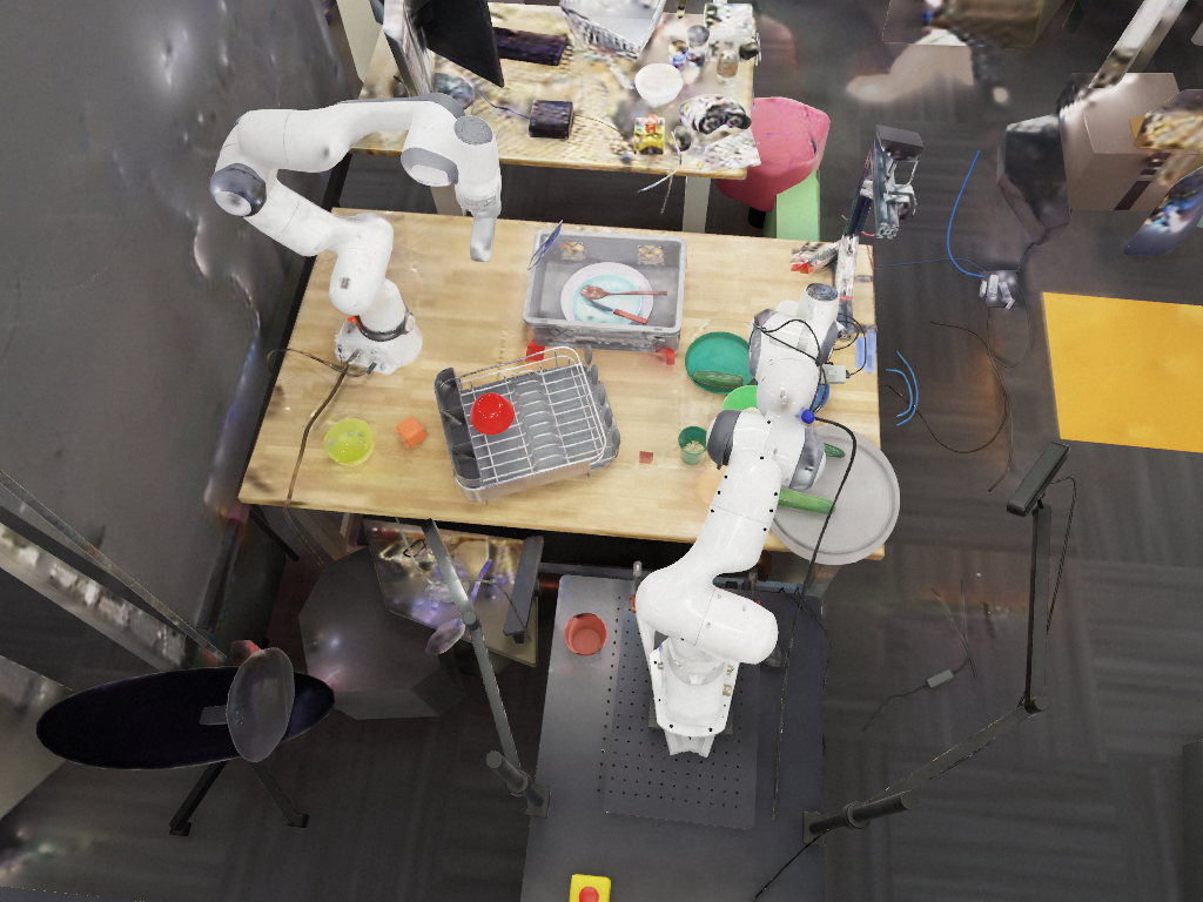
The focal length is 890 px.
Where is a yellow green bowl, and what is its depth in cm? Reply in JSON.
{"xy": [345, 449], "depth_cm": 219.2}
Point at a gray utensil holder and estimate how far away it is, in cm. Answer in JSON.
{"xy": [452, 417], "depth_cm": 209.7}
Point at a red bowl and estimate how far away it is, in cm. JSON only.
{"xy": [492, 408], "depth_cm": 211.6}
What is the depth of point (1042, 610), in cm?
154.1
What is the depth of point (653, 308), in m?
2.351
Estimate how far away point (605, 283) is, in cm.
238.3
